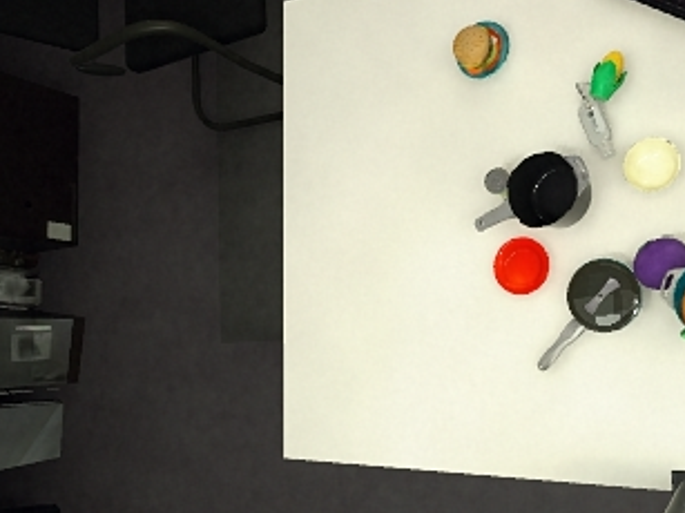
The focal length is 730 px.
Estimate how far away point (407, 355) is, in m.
1.288
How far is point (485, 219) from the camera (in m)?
1.163
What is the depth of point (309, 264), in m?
1.400
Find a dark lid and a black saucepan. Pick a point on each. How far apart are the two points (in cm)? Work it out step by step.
Dark lid: at (590, 299), depth ~ 110.8 cm
Black saucepan: at (554, 199), depth ~ 117.7 cm
Difference across the image ~ 16.5 cm
Depth difference = 117.7 - 110.8 = 6.9 cm
Distance = sqrt(difference across the image**2 + depth difference**2) = sqrt(16.5**2 + 6.9**2) = 17.9 cm
